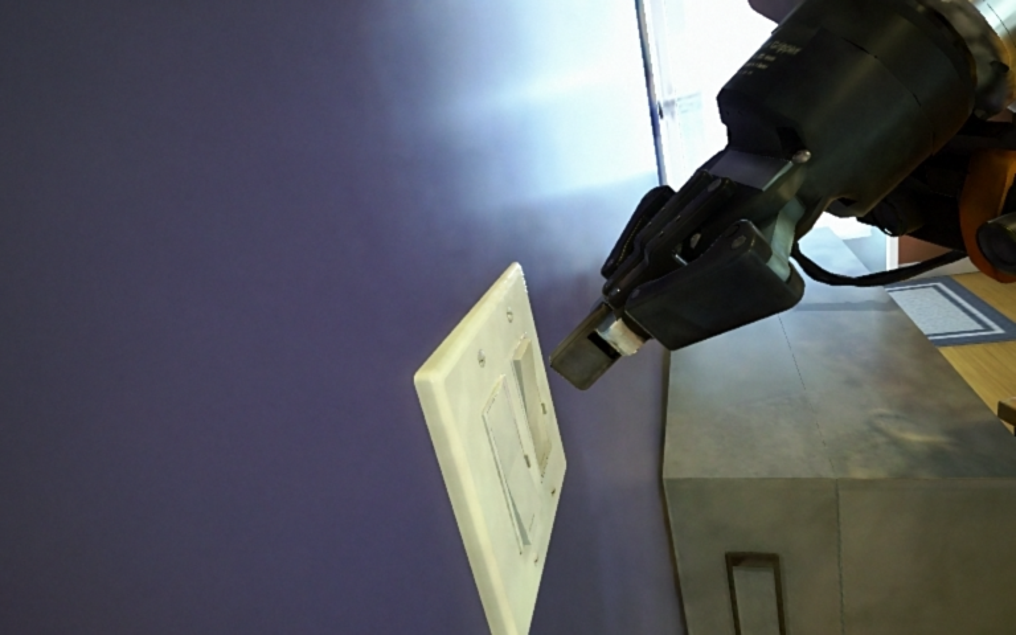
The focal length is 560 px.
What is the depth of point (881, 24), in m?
0.181
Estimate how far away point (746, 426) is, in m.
0.881
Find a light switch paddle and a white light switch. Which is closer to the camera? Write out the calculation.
Light switch paddle: at (506, 437), depth ≈ 22.3 cm
White light switch: at (467, 442), depth ≈ 18.9 cm
Comparison: 18.9 < 22.3
Closer: white light switch
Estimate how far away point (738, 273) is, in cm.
17.9
